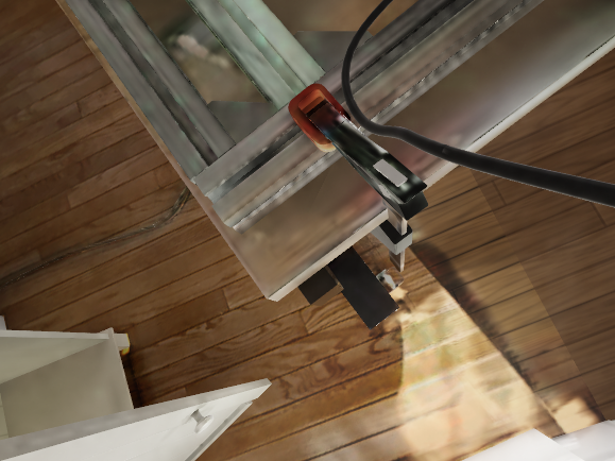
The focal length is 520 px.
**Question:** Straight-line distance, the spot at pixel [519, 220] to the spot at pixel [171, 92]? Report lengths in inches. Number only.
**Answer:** 35.1

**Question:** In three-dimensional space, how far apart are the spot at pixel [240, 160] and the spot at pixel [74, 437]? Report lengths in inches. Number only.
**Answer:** 10.3

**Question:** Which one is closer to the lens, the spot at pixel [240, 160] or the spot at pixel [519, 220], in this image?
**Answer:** spot at pixel [240, 160]

